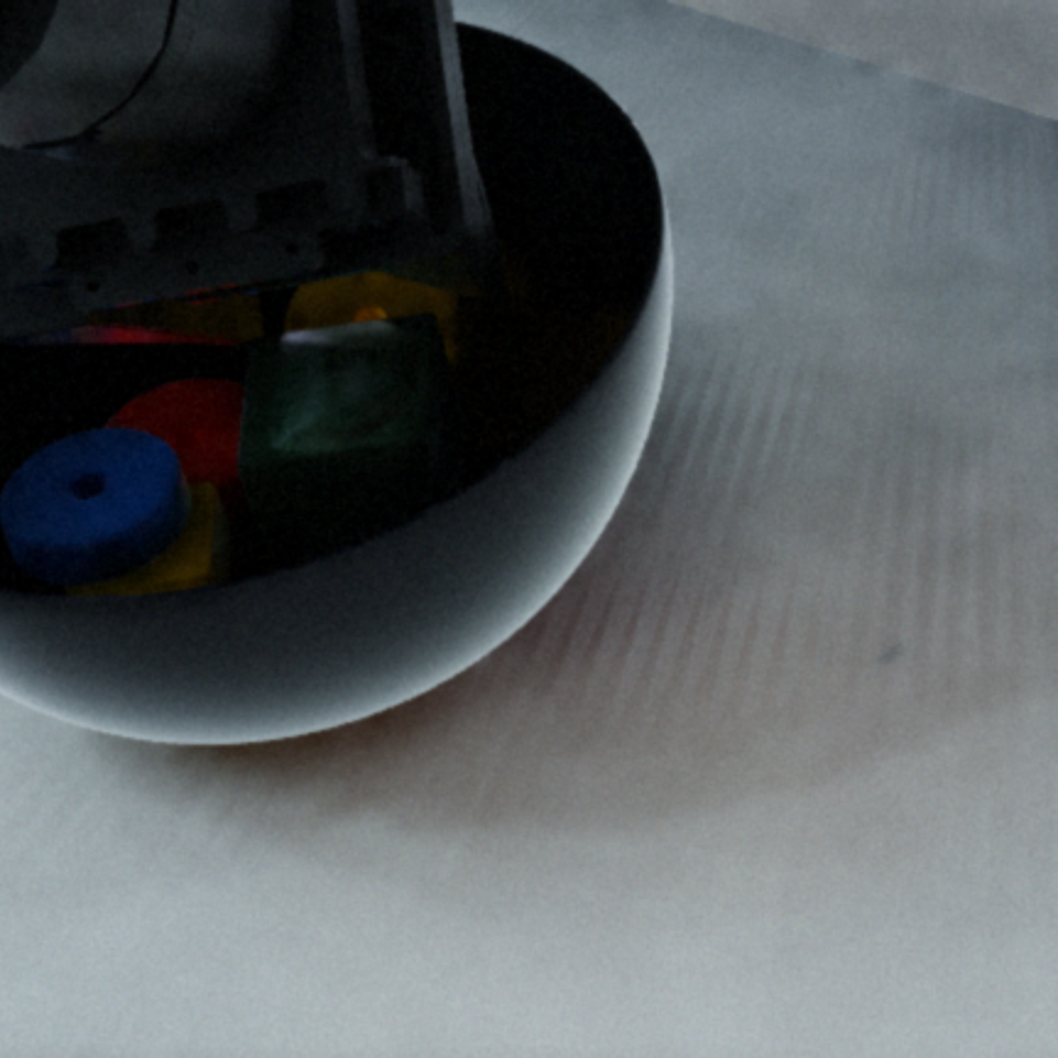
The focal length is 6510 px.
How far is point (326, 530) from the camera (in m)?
1.25
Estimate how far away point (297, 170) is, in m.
1.19
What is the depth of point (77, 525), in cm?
124.4
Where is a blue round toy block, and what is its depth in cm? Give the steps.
Location: (118, 527)
Opposite edges: (5, 536), (183, 477)
Size in pixels = sqrt((183 - 5)**2 + (536 - 477)**2) = 188 px
Real size ~ 3.6 cm
Depth = focal length * real size / size in pixels = 6510 * 3.6 / 188 = 124.7 cm
